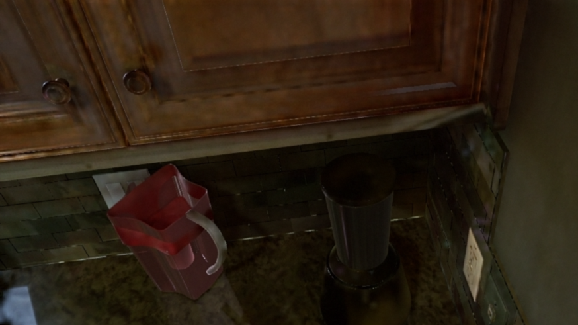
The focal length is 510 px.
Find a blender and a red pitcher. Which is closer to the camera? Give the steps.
Blender: pixel (362, 216), depth ≈ 82.8 cm
Red pitcher: pixel (170, 231), depth ≈ 95.3 cm
Compare the depths: 82.8 < 95.3
Closer: blender
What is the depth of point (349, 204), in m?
0.805
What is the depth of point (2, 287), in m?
1.181
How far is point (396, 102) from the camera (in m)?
0.662
